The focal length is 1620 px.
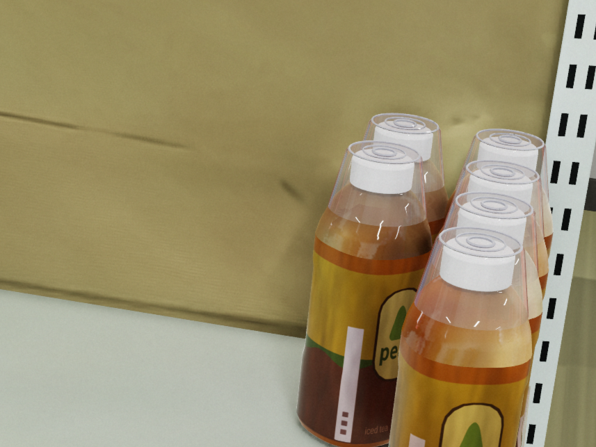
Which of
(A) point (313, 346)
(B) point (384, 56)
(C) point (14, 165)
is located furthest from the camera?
(C) point (14, 165)

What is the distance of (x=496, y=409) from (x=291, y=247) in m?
0.33

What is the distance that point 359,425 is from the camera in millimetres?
999

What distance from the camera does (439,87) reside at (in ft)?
3.52

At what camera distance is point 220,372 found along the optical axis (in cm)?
110.1

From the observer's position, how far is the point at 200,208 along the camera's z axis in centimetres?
113.6

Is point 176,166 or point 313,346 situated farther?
point 176,166

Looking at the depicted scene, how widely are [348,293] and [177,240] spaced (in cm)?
21.3

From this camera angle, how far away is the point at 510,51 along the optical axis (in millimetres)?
1056

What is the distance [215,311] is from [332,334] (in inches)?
7.91

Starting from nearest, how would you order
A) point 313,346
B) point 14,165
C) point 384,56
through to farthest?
point 313,346 → point 384,56 → point 14,165

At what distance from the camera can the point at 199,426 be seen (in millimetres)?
1023

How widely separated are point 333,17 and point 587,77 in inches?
6.69

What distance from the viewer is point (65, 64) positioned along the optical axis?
3.604 ft

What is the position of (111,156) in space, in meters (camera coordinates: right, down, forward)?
(-0.128, -0.046, 1.123)

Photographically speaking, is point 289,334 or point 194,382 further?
point 289,334

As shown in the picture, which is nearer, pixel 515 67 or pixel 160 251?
pixel 515 67

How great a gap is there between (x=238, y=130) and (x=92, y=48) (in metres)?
0.11

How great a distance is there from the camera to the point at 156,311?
1185 millimetres

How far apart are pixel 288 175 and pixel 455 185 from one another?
4.49 inches

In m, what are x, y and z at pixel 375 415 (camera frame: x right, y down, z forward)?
(0.048, 0.119, 1.000)

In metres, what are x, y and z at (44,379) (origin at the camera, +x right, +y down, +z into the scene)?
(-0.166, 0.102, 1.066)

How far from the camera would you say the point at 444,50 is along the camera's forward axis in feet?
3.49
